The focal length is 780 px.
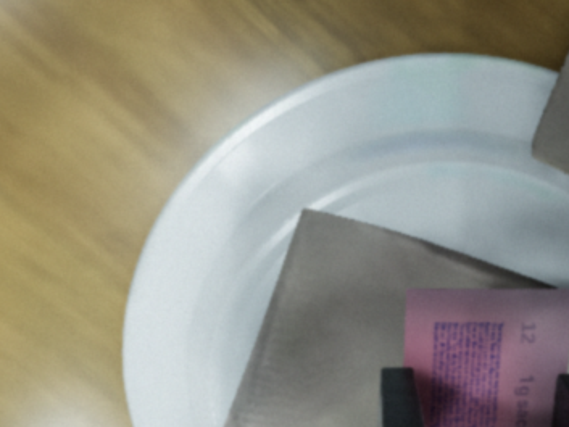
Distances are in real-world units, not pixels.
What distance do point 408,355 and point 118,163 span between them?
10.8 centimetres

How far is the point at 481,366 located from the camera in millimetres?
161

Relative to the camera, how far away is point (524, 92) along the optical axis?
212 mm

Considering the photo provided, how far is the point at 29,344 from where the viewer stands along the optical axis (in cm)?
24.1

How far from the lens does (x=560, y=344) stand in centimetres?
15.9

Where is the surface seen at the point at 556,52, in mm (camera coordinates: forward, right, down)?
(213, 75, -44)

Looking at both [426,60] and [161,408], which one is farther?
[161,408]

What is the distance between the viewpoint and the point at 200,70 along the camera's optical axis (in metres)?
0.22

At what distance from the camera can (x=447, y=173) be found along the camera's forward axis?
0.21 m

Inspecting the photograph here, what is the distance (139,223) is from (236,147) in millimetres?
37

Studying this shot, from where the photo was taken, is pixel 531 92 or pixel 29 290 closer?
pixel 531 92

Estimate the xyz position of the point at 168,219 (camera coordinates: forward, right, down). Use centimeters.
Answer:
(22.7, -3.3, 0.2)

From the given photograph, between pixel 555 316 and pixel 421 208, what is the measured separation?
0.06m

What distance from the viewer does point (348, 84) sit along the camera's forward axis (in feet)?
0.71

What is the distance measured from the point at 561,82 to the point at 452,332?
0.09 meters

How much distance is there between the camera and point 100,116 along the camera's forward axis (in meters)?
0.23
